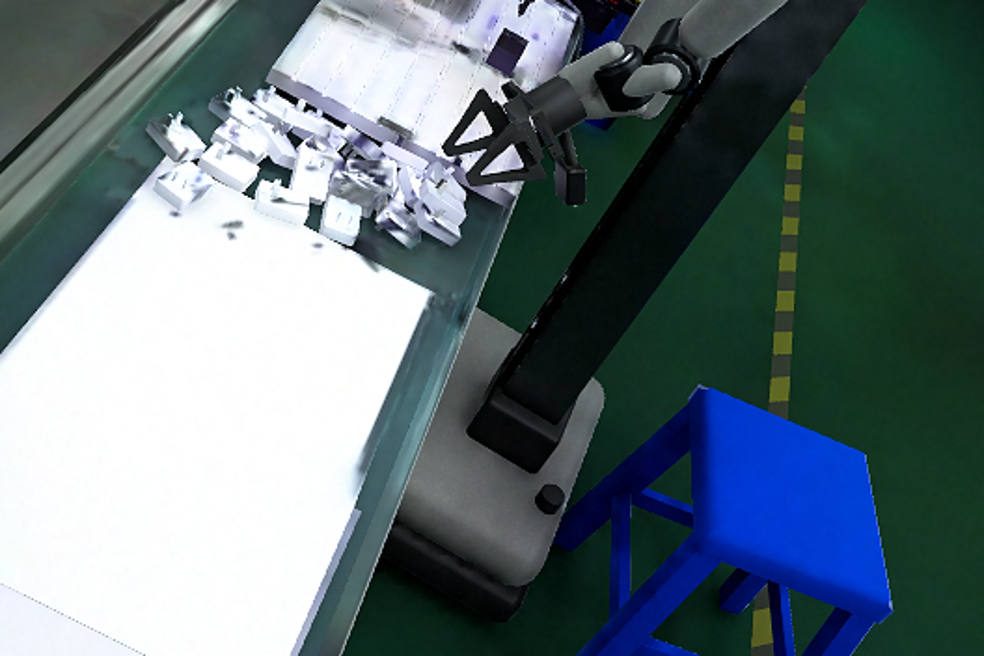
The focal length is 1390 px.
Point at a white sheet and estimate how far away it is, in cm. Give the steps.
Position in the image: (239, 345)
Endpoints: (15, 335), (353, 504)
Span in pixels = sqrt((353 - 15)^2 + (504 - 335)^2) = 378 px
True span: about 31.5 cm
Depth = focal length * true span / span in pixels = 1390 * 31.5 / 378 = 115.8 cm
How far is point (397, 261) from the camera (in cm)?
146.1
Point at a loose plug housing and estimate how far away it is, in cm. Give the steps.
Position in the image: (215, 166)
Endpoints: (207, 151), (251, 183)
Span in pixels = sqrt((251 - 207)^2 + (183 - 151)^2) = 54 px
True span: about 5.6 cm
Depth = focal length * true span / span in pixels = 1390 * 5.6 / 54 = 144.1 cm
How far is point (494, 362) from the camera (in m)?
2.282
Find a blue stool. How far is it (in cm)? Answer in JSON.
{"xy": [819, 513], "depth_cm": 197.7}
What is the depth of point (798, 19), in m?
1.693
